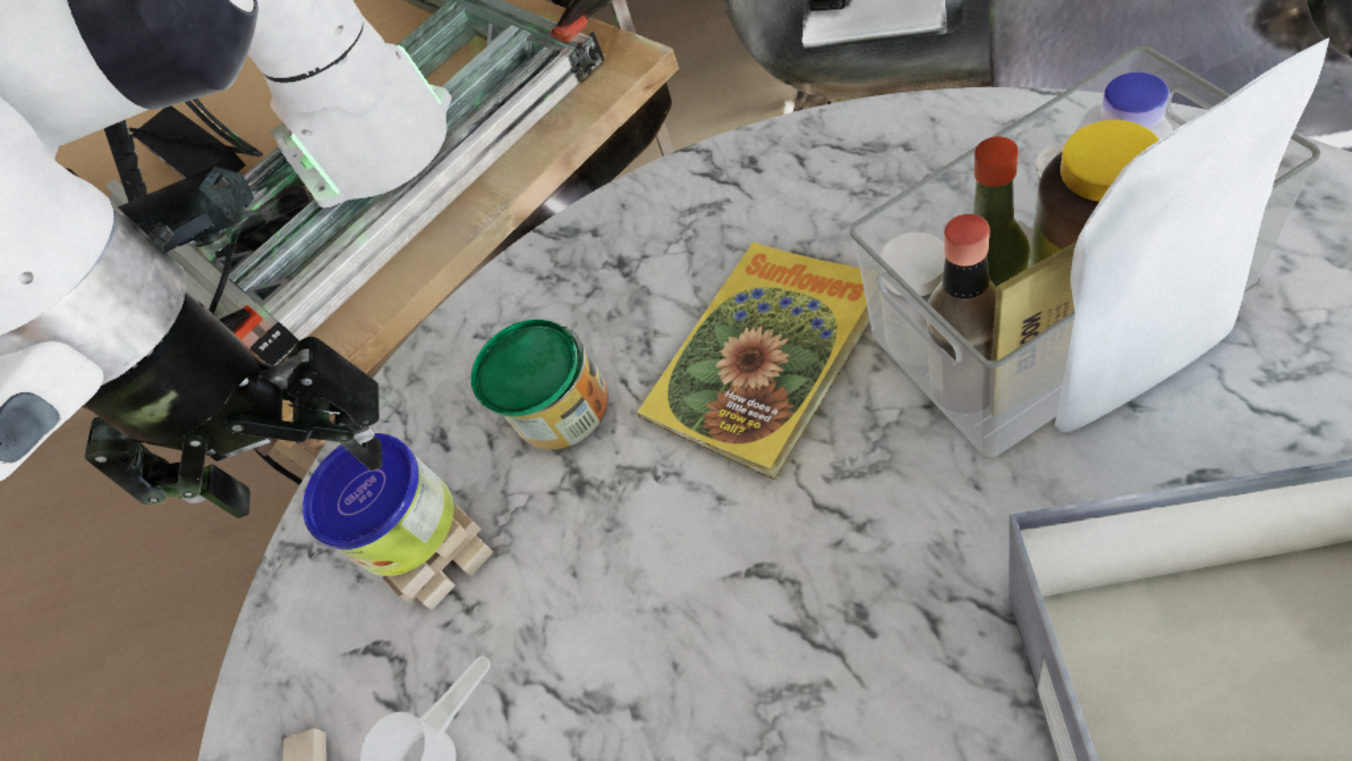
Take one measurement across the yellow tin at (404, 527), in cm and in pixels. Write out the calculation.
Real span ≈ 8.1 cm
Edge pixels: (368, 571), (444, 482)
Span in the image = √((444 - 368)² + (571 - 482)²) = 117 px
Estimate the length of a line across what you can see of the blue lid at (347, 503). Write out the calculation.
Real span ≈ 8.6 cm
Edge pixels: (314, 537), (406, 445)
Span in the image = √((406 - 314)² + (537 - 445)²) = 130 px
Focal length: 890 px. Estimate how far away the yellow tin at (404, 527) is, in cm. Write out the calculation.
Distance = focal length · real span / span in the image = 890 · 8.1 / 117 = 61.6 cm
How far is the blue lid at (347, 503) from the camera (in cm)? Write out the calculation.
Distance = focal length · real span / span in the image = 890 · 8.6 / 130 = 58.9 cm
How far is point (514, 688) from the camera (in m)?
0.63
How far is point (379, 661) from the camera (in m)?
0.67
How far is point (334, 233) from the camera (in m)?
0.97
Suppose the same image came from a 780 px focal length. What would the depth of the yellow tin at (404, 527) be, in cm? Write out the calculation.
Distance = focal length · real span / span in the image = 780 · 8.1 / 117 = 54.0 cm
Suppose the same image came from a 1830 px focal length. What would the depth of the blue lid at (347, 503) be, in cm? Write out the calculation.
Distance = focal length · real span / span in the image = 1830 · 8.6 / 130 = 121.1 cm
